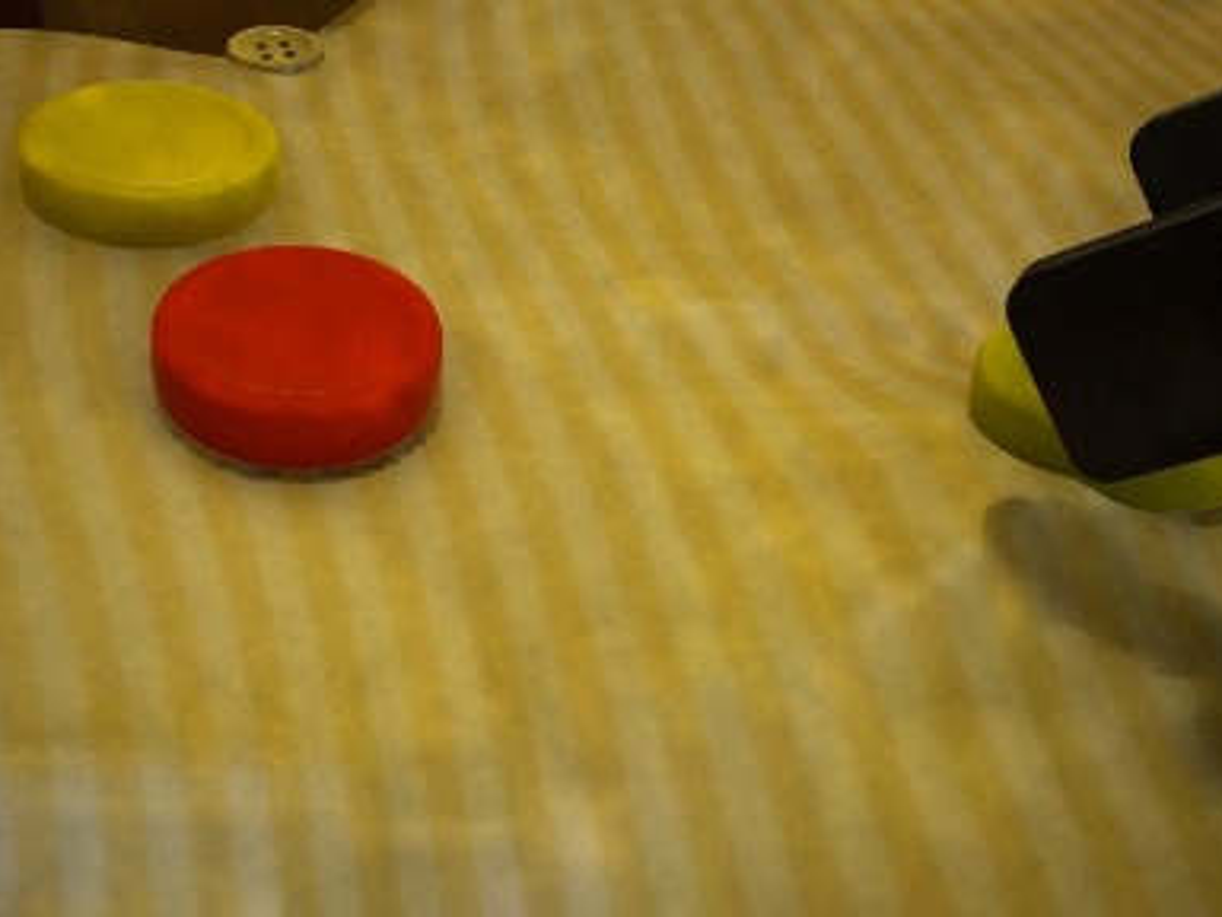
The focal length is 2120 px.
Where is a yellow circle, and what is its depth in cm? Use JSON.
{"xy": [160, 167], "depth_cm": 25.8}
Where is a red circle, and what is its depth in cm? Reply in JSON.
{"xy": [284, 332], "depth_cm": 23.3}
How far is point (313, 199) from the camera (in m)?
0.267
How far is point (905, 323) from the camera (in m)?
0.260
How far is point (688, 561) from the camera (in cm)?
21.9
